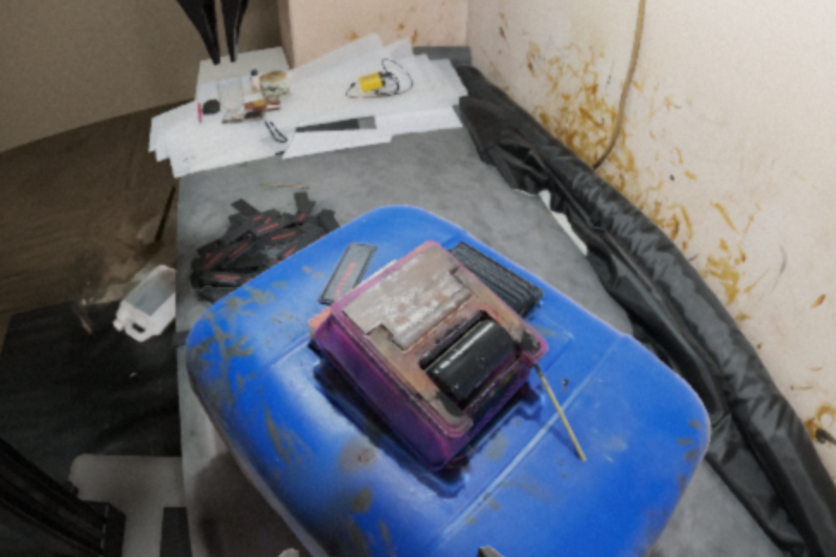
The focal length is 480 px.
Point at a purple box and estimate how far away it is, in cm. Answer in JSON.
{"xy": [410, 361], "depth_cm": 23.2}
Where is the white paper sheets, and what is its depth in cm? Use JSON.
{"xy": [184, 131], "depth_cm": 95.8}
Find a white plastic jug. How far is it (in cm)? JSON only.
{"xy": [152, 298], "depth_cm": 146.2}
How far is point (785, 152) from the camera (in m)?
0.40
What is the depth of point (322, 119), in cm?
97.4
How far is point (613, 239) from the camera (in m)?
0.66
